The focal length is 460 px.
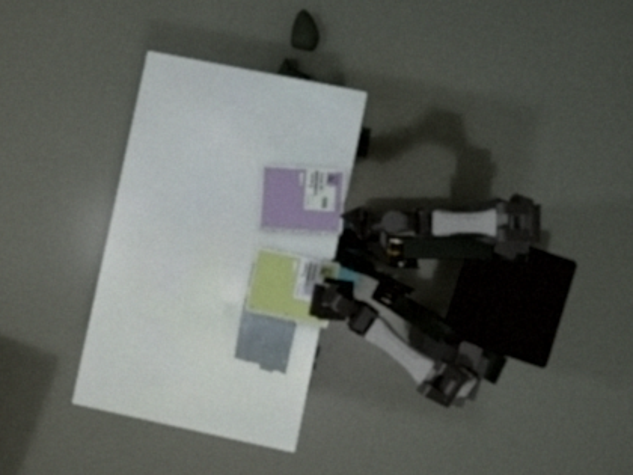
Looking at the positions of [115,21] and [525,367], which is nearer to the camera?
[525,367]

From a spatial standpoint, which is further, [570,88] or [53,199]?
[53,199]

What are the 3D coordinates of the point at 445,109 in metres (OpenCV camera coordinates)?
(0.613, -0.608, 2.139)

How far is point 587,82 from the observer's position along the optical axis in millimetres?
2085

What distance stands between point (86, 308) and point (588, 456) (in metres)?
2.44

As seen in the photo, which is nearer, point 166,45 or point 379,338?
point 379,338

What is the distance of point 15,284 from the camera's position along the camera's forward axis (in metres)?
2.31

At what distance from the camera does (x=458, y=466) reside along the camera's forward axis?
2152mm

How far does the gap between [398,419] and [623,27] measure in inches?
83.48

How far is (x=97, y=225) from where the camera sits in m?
2.28

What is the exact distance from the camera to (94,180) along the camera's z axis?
7.467ft

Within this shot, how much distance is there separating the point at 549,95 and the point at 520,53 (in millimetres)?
242

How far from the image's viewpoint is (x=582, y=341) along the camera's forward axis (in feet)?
6.89

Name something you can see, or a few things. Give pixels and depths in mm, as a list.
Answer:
- purple notebook [300, 192]: 1447 mm

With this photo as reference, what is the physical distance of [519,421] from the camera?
2.13m

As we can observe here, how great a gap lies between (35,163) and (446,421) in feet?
7.61

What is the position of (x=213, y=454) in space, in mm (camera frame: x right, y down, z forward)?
(-481, 1018, 2243)

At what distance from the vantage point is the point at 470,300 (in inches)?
66.98
